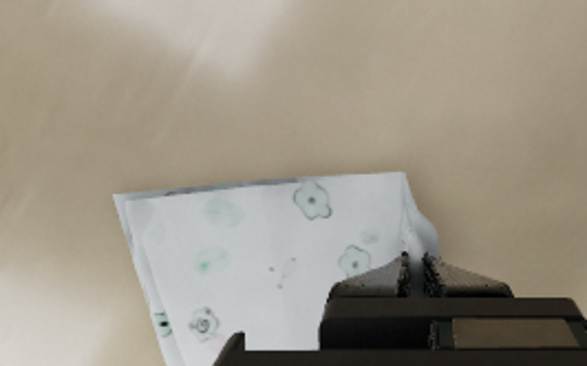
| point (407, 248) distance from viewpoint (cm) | 19.7 |
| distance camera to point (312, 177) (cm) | 20.4 |
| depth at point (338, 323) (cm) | 12.6 |
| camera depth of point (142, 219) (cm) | 23.2 |
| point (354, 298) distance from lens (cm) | 13.1 |
